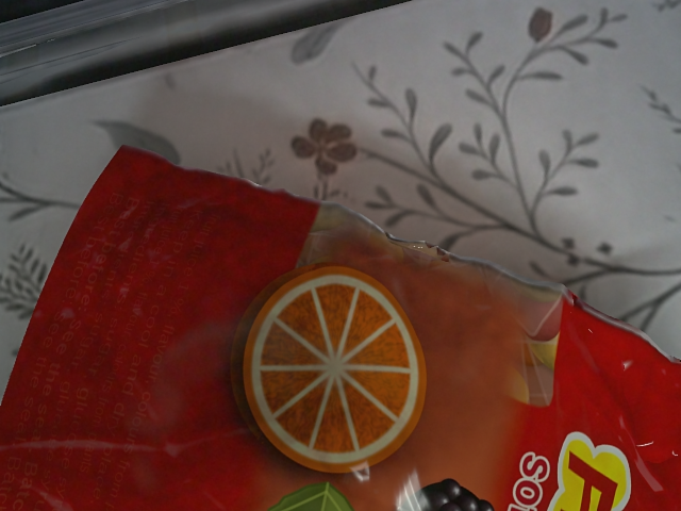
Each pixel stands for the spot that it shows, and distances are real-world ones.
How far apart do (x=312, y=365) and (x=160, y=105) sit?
0.120m

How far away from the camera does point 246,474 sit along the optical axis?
0.154 metres

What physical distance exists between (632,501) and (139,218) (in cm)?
13.3

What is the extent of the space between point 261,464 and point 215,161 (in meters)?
0.108

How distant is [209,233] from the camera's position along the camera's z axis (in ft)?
0.536

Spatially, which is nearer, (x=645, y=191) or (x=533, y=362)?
(x=533, y=362)

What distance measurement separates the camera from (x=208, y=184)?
6.90 inches

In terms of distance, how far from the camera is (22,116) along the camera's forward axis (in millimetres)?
236

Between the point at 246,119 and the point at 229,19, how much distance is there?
1.69 inches

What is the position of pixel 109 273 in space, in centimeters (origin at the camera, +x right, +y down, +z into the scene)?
(-5.1, 0.4, 16.5)

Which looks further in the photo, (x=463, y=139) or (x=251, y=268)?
(x=463, y=139)

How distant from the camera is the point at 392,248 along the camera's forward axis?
169 mm

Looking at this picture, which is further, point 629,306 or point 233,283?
point 629,306

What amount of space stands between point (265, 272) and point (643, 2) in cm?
16.3

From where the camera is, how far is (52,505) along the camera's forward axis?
0.159 metres

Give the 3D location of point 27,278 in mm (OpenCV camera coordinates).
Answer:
(-95, 7, 225)

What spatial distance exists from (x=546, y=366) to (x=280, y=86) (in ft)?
0.408

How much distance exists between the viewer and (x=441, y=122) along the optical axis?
0.233 meters

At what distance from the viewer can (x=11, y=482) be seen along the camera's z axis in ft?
0.529

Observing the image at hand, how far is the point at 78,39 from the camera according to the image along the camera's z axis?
259mm

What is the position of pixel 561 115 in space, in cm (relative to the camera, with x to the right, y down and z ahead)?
(6.9, -4.4, 23.2)
